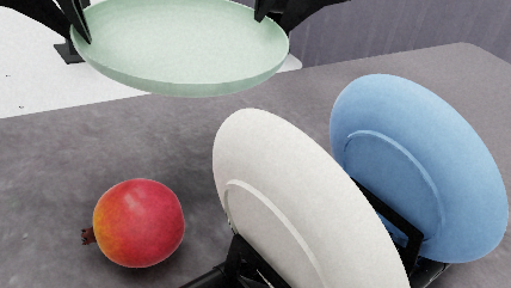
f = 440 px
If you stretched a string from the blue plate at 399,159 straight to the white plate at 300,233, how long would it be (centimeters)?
14.2
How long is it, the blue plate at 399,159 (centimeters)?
18.5
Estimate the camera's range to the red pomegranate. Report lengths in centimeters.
37.0
